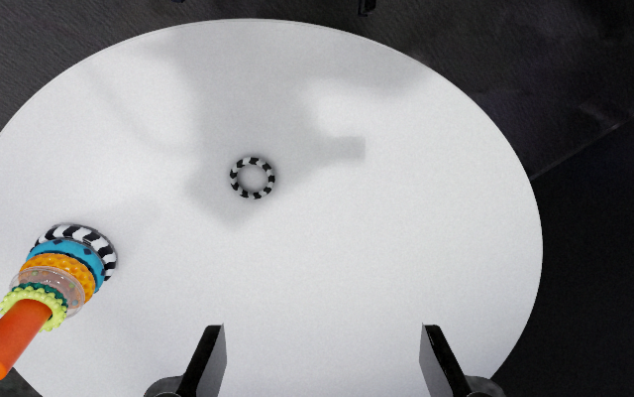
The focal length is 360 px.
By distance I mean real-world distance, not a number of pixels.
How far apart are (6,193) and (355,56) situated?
0.490 metres

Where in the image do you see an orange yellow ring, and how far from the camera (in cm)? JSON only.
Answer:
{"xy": [76, 273], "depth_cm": 45.7}

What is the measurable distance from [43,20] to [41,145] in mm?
1224

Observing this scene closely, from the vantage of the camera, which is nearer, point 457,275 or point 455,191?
point 455,191

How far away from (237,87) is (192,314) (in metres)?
0.375

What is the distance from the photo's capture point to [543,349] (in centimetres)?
116.4

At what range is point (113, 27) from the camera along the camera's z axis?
4.386ft

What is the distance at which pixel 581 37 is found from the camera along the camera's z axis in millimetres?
1451

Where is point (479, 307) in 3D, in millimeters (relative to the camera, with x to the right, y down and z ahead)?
(282, 188, 623)

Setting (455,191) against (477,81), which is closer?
(455,191)

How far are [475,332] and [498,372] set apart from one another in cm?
71.7

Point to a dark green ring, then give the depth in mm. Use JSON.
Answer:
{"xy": [56, 293], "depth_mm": 432}

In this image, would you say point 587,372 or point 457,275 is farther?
point 587,372

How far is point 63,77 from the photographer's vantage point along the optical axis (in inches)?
16.57

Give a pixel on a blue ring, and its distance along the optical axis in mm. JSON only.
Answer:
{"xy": [79, 250], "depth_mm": 475}

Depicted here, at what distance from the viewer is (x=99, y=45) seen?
1361 mm

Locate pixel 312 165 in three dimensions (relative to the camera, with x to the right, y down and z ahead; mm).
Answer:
(-6, -45, 488)

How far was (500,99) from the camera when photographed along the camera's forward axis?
1.547m

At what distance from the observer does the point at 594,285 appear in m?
1.205

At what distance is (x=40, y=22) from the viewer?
1.316m
